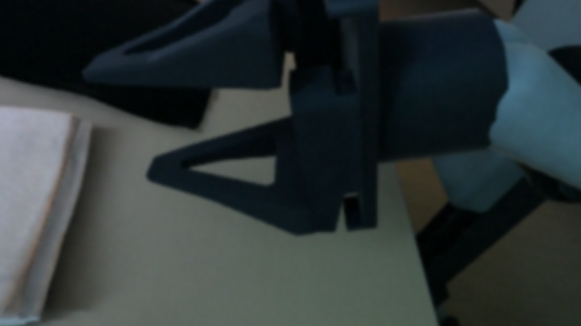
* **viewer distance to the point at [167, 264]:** 252 mm
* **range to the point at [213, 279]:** 255 mm
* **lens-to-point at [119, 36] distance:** 430 mm
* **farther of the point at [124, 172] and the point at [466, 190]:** The point at [466, 190]
